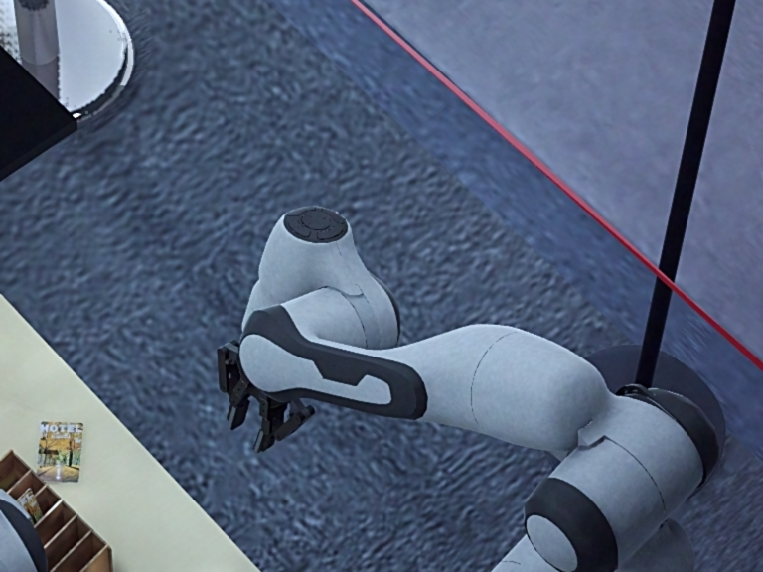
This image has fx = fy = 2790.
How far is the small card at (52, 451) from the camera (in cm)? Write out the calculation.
Physical size ≈ 5.4 cm
Edges: (37, 450), (81, 453)
Size in pixels = √((81 - 37)² + (453 - 450)²) = 44 px
Distance = focal length · physical size / size in pixels = 2790 · 5.4 / 44 = 342.4 cm
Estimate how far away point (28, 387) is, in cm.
352.9
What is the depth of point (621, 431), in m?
2.70
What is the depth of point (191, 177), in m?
4.62
